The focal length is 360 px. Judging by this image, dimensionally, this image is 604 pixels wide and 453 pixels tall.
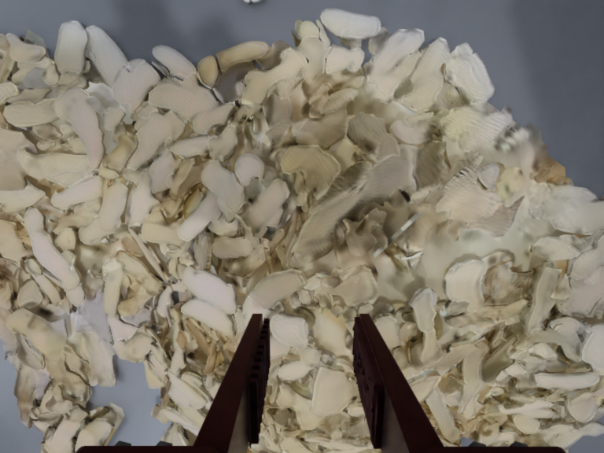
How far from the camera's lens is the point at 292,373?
9.02 inches

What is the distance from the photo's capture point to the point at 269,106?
0.25 meters

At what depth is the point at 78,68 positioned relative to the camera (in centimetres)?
26.4

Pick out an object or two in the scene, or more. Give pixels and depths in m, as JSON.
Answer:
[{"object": "mushroom slice", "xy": [375, 229], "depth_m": 0.204}]

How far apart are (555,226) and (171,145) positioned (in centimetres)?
30.5

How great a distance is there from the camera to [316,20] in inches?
10.34

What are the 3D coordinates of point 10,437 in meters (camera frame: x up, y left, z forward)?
(-0.199, 0.275, 0.336)

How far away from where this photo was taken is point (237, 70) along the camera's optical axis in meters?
0.27

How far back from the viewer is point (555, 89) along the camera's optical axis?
278 mm

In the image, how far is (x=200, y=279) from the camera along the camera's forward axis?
0.23 meters

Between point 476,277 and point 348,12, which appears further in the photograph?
point 348,12

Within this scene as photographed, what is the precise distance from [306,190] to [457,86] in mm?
154

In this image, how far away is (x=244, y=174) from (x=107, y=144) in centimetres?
13.2

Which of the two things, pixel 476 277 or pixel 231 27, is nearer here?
pixel 476 277

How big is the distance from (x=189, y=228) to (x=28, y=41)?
0.613 ft

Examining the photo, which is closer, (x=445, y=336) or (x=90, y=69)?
(x=445, y=336)

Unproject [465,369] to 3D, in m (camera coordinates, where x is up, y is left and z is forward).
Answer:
(-0.108, -0.124, 0.269)

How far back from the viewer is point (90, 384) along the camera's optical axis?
12.68 inches
